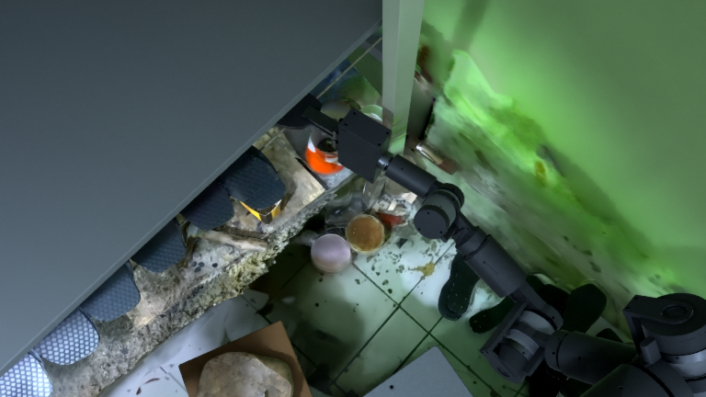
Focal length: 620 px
Please tell me the depth of the spot at pixel (91, 98) as seen from the camera.
Answer:
75.7 cm
Is the reddish-brown scrap @ (395, 222) nearer the camera than the spot at pixel (413, 391), or is it the reverse?
Answer:
the spot at pixel (413, 391)
How far apart are the dark shoe sole @ (454, 316) and the spot at pixel (413, 391) in real space, point to point?
Answer:
40.4 cm
Now find how far the reddish-brown scrap @ (395, 222) is from the spot at pixel (165, 187).
Answer:
126.4 cm
Determine whether the spot at pixel (303, 200) is positioned at a distance of less than 100 cm from the camera. (yes/no)
Answer:
no
How much distance separates the camera from the dark shoe sole @ (454, 316)?
Answer:
179.7 cm
Need depth of the spot at pixel (165, 187) from the camera.
Answer:
71.9 cm
How far does the spot at pixel (106, 68) lie from the point of view of this shot?
Answer:
77.3 cm
